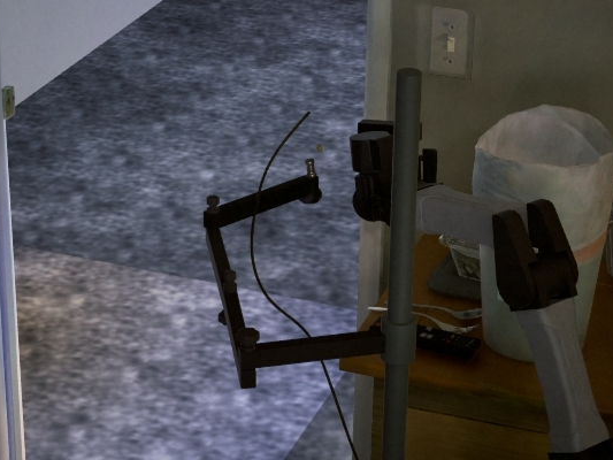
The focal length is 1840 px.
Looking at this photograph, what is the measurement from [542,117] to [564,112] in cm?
3.4

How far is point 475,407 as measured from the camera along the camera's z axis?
2761 millimetres

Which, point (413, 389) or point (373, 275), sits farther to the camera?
point (373, 275)

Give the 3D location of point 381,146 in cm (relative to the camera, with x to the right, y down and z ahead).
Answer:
(10.5, -11.7, 257.7)

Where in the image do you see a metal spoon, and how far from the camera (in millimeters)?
[476, 312], 2866 millimeters

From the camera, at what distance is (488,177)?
262.7 cm

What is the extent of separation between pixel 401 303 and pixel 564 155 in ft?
2.171

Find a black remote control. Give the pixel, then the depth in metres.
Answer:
[423,335], 2.768 metres

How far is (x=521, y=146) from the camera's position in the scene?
2.787 m

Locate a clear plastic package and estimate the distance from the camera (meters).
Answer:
(462, 262), 2.974 meters

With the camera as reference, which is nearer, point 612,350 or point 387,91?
point 612,350

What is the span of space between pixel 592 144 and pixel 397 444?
2.223 feet

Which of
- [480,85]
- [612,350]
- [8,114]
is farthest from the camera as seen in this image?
[8,114]

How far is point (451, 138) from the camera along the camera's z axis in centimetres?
309.9

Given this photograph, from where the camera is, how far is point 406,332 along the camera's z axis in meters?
2.226

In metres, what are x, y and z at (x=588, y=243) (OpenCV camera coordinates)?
(0.407, 0.019, 2.659)

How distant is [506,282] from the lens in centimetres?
239.1

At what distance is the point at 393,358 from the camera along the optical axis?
88.20 inches

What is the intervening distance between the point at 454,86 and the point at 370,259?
36.0 centimetres

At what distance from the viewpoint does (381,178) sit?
2582 millimetres
